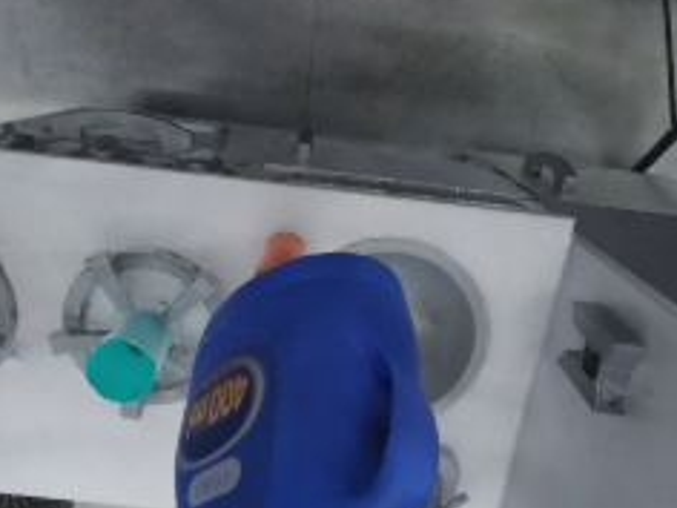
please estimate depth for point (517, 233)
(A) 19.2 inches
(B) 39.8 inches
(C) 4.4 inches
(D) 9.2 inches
A

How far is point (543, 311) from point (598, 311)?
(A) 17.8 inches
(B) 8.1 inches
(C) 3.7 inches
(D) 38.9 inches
C

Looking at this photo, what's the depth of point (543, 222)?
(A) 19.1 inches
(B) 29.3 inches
A

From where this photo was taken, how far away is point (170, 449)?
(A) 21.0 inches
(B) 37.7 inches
A

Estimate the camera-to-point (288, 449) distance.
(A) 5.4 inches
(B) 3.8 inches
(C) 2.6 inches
A

